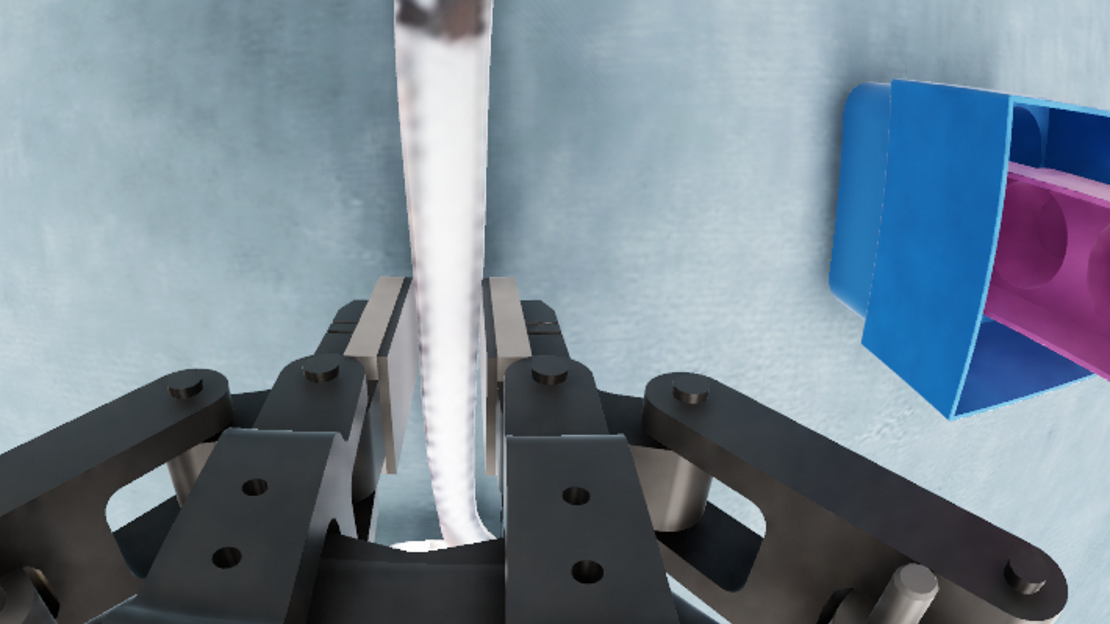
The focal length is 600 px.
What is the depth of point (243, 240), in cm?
13.8
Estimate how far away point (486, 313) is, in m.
0.101
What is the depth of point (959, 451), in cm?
16.1
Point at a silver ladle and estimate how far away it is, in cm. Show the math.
Pixel: (429, 41)
Opposite edges: (398, 102), (487, 103)
Apparent span = √((487 - 398)² + (103 - 102)²) = 89 px
Physical span ≈ 1.6 cm
Distance = focal length × physical span / apparent span = 600 × 1.6 / 89 = 10.8 cm
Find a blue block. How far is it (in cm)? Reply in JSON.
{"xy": [920, 155], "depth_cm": 9.6}
